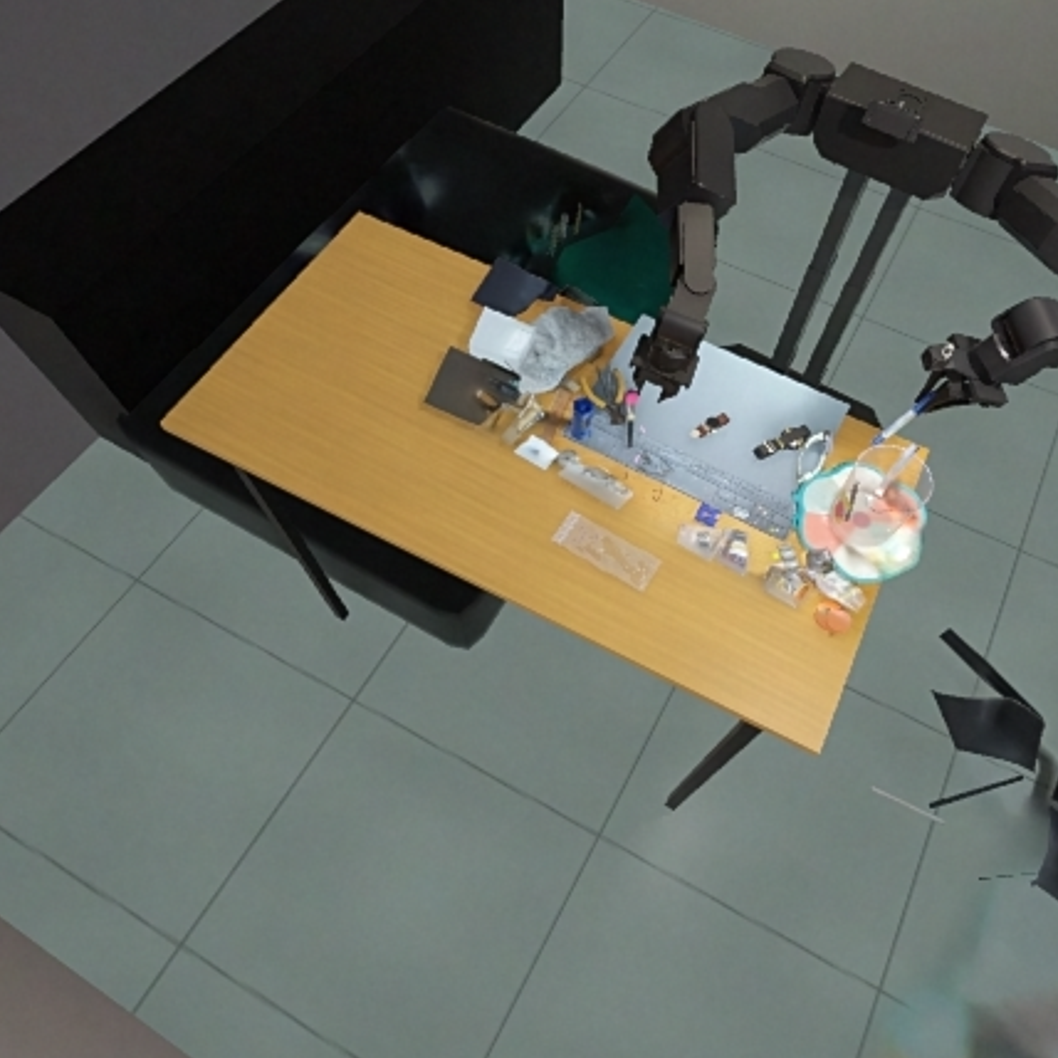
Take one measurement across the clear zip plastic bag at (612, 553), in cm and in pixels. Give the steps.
Physical size ~ 17.4 cm
Endpoints: (561, 526), (652, 575)
Apparent size = sqrt((652 - 561)**2 + (575 - 526)**2) = 103 px
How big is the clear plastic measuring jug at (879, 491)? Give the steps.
Physical size ~ 16.8 cm
Endpoints: (838, 531), (916, 457)
Apparent size = sqrt((916 - 838)**2 + (531 - 457)**2) = 108 px
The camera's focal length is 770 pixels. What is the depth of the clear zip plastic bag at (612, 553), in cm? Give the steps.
Distance from the camera = focal length * physical size / apparent size = 770 * 17.4 / 103 = 130.1 cm
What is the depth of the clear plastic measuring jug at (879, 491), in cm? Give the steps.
Distance from the camera = focal length * physical size / apparent size = 770 * 16.8 / 108 = 119.8 cm
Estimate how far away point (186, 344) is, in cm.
225.0
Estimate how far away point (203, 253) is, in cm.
215.3
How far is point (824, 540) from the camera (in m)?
1.298
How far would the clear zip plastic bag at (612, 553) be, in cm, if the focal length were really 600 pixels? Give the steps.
Distance from the camera = focal length * physical size / apparent size = 600 * 17.4 / 103 = 101.4 cm
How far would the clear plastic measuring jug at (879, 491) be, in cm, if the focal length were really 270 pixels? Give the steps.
Distance from the camera = focal length * physical size / apparent size = 270 * 16.8 / 108 = 42.0 cm
